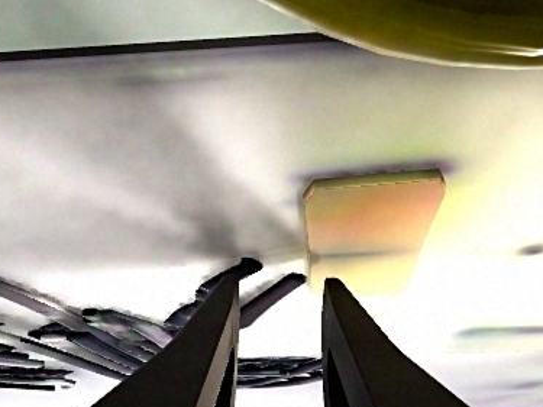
From where this photo was taken, how far away is the spot at pixel 252,183? Answer in inches.

3.5

Estimate how far from the lens the yellow handled scissors @ 465,23 is. Answer in inches.

1.8

Camera-wise, the spot at pixel 183,391 or the spot at pixel 213,209, which is closer?

spot at pixel 183,391

Say which is more distant from the camera: the spot at pixel 199,293 or the spot at pixel 288,174.

spot at pixel 199,293

